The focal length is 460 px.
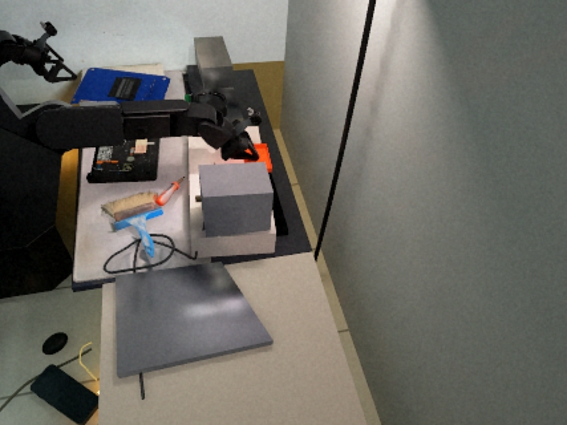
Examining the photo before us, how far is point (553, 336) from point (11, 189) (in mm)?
1330

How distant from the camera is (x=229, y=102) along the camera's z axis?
142.4cm

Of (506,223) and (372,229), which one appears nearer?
(506,223)

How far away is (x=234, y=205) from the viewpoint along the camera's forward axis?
3.279 ft

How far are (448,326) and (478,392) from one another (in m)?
0.112

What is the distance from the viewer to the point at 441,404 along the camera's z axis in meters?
0.841

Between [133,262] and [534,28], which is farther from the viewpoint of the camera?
[133,262]

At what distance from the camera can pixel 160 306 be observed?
1.002m

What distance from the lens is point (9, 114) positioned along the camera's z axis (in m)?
0.922

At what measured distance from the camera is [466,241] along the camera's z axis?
0.694 metres

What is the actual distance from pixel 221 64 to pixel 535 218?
1100 millimetres

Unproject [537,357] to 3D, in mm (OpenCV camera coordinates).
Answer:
(320, 183, 574)

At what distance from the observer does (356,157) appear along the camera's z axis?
3.610 feet

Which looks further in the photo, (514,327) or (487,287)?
(487,287)

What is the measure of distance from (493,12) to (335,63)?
0.615 m

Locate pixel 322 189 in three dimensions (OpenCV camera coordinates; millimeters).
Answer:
(119, -72, 1424)

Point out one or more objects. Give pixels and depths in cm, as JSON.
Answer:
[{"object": "grey rectangular slab", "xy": [186, 318], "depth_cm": 98.7}, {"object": "black laptop component", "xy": [130, 86], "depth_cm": 146.5}, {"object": "blue bottom cover", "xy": [102, 81], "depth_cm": 147.3}, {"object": "grey box", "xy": [235, 210], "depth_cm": 101.3}]

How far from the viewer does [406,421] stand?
1009mm
